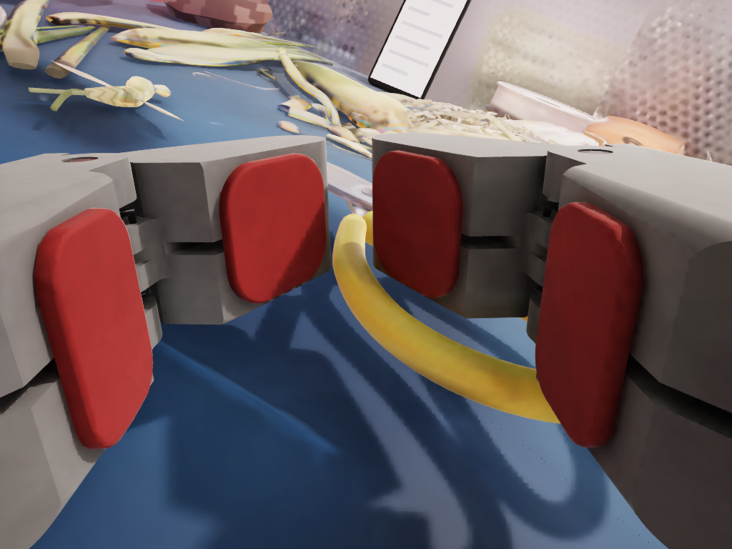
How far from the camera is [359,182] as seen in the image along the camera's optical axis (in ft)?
0.68

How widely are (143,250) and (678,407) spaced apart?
0.294ft

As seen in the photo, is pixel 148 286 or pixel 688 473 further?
pixel 148 286

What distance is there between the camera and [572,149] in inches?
3.61

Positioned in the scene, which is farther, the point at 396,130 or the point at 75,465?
the point at 396,130

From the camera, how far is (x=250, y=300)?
10.7cm

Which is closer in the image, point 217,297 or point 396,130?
point 217,297

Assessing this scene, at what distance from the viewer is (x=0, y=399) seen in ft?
0.18

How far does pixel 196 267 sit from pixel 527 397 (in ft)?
0.23

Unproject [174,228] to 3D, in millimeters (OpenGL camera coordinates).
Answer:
(-38, 9, -98)

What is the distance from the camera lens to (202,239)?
3.88 inches

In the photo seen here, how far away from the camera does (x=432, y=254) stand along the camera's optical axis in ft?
0.35

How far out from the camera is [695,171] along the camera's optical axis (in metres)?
0.07

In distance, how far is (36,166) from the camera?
82 mm

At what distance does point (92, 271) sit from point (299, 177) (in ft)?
0.19

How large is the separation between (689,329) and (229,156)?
0.08m

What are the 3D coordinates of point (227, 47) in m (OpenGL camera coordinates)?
(-0.126, 0.206, -0.453)
